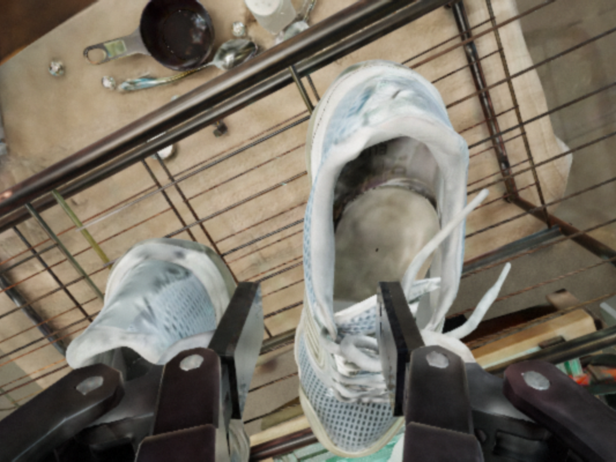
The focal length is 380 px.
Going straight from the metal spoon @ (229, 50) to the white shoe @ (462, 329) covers 482 millimeters.
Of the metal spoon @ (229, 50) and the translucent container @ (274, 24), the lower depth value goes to the translucent container.
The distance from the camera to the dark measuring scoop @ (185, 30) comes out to 505 millimeters.
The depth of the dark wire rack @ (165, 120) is 238 millimeters.
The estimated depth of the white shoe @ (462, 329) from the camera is 164 millimeters.
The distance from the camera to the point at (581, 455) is 62 millimeters.
